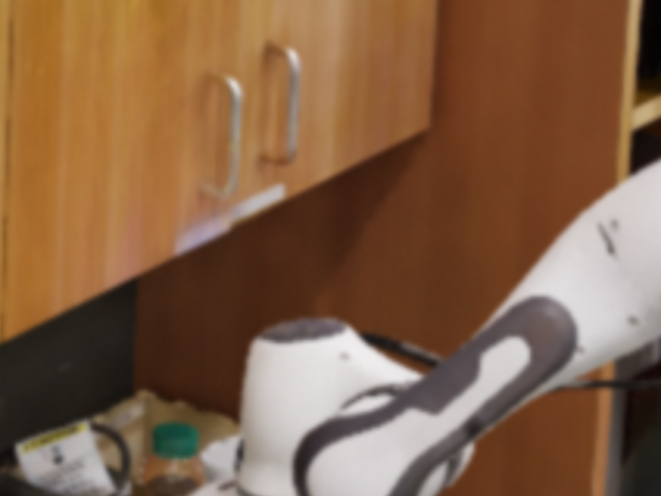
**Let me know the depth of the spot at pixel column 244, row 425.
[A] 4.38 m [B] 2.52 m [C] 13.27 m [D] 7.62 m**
[A] 4.38 m

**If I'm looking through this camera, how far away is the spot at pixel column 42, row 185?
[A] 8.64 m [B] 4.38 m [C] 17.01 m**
[B] 4.38 m

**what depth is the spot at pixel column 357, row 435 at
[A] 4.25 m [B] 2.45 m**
[A] 4.25 m

